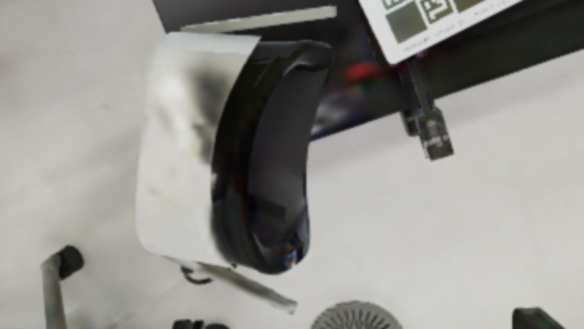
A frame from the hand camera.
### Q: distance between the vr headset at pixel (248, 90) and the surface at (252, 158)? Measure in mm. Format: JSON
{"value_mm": 98}

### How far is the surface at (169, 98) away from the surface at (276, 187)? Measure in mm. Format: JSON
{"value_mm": 126}

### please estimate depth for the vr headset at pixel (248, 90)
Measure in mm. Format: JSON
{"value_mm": 341}

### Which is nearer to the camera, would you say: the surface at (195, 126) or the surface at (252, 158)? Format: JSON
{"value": "surface at (195, 126)"}

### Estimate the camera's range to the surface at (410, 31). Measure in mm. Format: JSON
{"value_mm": 354}

